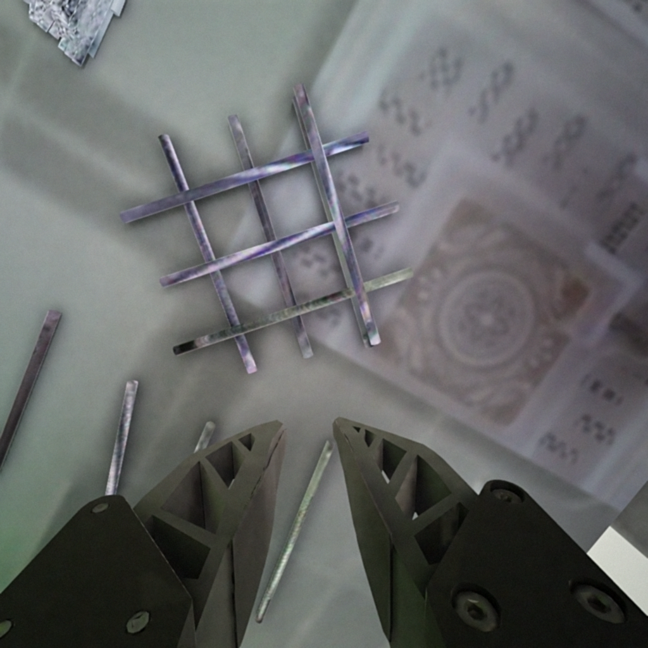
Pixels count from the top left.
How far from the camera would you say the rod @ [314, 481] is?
The camera is 6.7 in from the rod @ [314, 481].
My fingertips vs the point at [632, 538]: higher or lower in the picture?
The fingertips are higher in the picture.
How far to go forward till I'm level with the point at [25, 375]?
The point at [25, 375]: 1.6 in.
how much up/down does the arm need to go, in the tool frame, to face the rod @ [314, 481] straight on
A correction of 2.0 in down.
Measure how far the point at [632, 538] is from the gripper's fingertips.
The fingertips are 9.6 in from the point at [632, 538].
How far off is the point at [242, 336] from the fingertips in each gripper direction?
Go 1.3 in left, 1.1 in up and 1.6 in forward.
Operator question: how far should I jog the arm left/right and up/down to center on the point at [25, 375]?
Needs 5.3 in left and 0.4 in up to point at the point at [25, 375].
